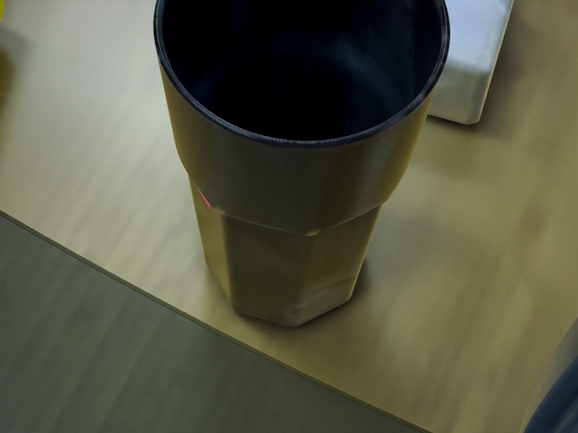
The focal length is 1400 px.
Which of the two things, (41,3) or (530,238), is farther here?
(41,3)

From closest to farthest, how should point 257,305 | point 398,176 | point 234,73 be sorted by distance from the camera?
point 398,176, point 234,73, point 257,305

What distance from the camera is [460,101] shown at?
19.33 inches

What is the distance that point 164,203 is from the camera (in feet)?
1.59

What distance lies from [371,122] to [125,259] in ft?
0.34

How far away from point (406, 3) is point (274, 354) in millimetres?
132

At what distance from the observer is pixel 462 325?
46.5 centimetres

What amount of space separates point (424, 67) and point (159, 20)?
2.96 inches

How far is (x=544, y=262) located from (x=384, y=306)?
0.06 meters

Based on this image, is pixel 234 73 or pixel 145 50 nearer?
pixel 234 73

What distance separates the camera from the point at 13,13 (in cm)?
52.3

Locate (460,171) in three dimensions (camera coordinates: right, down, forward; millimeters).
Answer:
(61, -16, 495)

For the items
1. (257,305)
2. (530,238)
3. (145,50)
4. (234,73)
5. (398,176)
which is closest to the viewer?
(398,176)

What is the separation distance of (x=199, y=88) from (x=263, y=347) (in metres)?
0.10

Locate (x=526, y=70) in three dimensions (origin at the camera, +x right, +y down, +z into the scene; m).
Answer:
(0.088, -0.054, 0.517)

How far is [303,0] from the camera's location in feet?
1.34

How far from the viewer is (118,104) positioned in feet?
1.65

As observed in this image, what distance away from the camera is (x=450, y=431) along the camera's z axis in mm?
447

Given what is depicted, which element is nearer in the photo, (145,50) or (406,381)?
(406,381)

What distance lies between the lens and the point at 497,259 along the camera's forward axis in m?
0.48

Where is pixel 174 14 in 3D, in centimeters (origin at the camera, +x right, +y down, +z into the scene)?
(-3.1, -5.4, 37.7)

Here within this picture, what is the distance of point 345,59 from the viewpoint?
41.9 centimetres

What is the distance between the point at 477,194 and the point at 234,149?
16.1 cm
